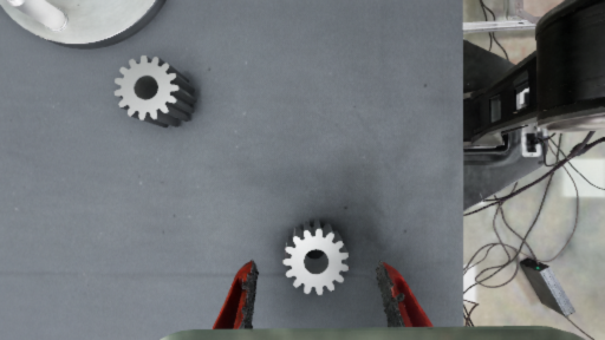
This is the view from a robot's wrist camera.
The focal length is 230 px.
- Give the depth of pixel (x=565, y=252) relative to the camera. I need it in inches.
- Looks like 41.2 in.
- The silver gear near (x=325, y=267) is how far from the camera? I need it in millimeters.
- The depth is 145 mm.
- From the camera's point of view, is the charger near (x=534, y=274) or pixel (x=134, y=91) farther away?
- The charger near (x=534, y=274) sits farther back.
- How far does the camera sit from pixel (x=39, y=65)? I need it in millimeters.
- Pixel (x=39, y=65) sits about 173 mm away.
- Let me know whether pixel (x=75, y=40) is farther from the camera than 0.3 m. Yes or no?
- no
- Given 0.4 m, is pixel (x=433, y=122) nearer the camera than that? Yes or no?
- yes
